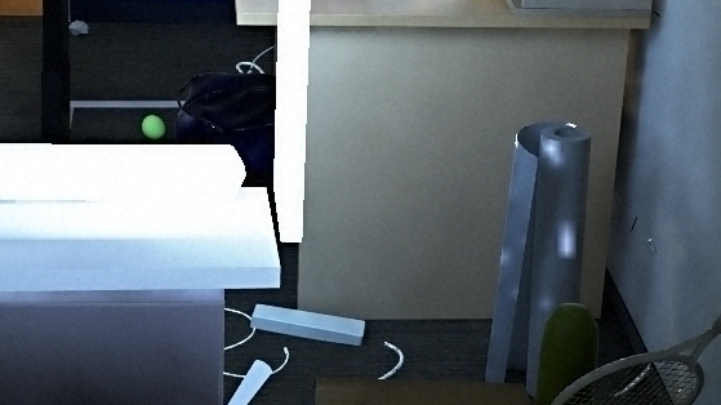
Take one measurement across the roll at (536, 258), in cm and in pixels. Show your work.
Actual span ≈ 16.1 cm
Edge pixels: (501, 254), (582, 264)
Span in pixels = √((582 - 501)² + (264 - 254)²) = 82 px
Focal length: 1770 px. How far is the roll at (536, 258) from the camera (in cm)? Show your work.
Depth = focal length × actual span / span in pixels = 1770 × 16.1 / 82 = 347.5 cm
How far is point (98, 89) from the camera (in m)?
5.105
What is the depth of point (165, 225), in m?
2.534
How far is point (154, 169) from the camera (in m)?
2.583
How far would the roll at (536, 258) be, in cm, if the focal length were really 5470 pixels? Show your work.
Depth = focal length × actual span / span in pixels = 5470 × 16.1 / 82 = 1074.0 cm
